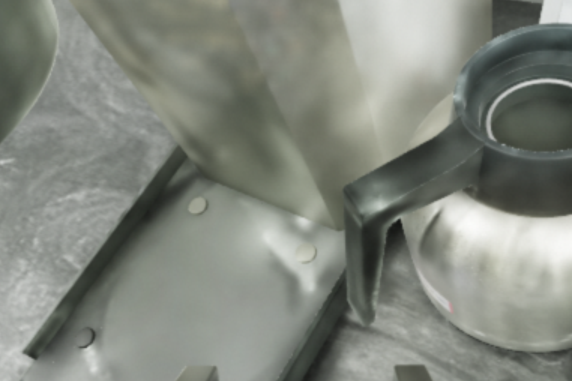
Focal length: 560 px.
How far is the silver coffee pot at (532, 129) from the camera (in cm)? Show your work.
Physical size ≈ 19.1 cm
Edges: (518, 28), (518, 352)
Size in the image = 352 - 28 = 324 px
Distance from the camera = focal length × physical size / size in the image = 560 × 19.1 / 324 = 33.0 cm
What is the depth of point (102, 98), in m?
0.618
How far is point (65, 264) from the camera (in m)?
0.520
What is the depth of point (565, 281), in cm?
28.5
